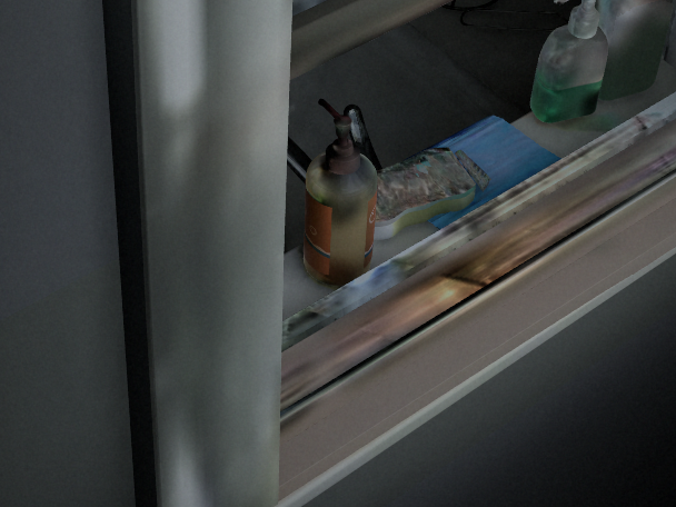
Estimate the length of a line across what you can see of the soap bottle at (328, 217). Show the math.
Real size ≈ 6.2 cm
Edges: (304, 216), (374, 221)
Apparent size = √((374 - 304)² + (221 - 216)²) = 70 px
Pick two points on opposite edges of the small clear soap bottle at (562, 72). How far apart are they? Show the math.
Real size ≈ 6.8 cm
Edges: (537, 67), (602, 80)
Apparent size = √((602 - 537)² + (80 - 67)²) = 66 px
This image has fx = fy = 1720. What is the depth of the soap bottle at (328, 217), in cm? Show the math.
Distance = focal length × real size / apparent size = 1720 × 6.2 / 70 = 152.3 cm
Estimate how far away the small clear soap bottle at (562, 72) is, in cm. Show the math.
Distance = focal length × real size / apparent size = 1720 × 6.8 / 66 = 177.2 cm
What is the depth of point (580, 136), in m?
1.733
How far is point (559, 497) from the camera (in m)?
1.931
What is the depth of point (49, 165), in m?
1.025
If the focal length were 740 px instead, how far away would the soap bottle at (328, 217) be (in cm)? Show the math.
Distance = focal length × real size / apparent size = 740 × 6.2 / 70 = 65.5 cm
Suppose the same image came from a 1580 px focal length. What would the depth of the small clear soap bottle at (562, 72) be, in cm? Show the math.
Distance = focal length × real size / apparent size = 1580 × 6.8 / 66 = 162.8 cm
